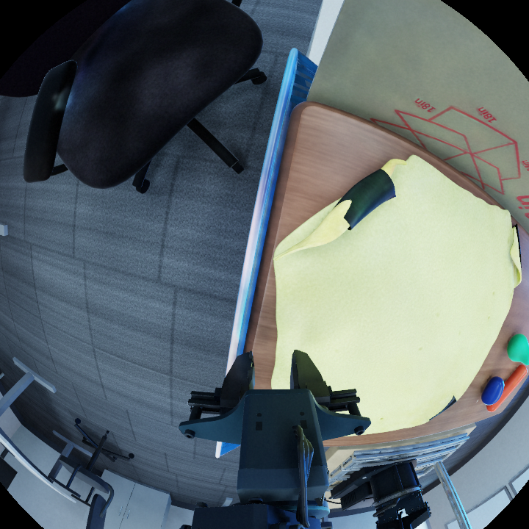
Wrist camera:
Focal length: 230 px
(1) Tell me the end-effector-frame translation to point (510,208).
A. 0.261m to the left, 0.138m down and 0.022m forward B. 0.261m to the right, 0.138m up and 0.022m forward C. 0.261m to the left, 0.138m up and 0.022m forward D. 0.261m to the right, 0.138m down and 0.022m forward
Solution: B
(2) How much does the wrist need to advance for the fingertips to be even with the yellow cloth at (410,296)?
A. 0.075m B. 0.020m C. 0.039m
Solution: B
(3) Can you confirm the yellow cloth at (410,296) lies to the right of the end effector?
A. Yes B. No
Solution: A
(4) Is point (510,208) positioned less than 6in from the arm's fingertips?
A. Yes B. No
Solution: B
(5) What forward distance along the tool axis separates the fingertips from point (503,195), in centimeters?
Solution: 1.4cm
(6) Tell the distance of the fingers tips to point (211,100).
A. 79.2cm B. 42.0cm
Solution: B
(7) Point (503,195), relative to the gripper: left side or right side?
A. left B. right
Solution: B
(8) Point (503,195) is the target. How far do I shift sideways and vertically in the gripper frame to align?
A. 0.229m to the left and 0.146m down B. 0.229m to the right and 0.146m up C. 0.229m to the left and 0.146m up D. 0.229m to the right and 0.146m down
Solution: B
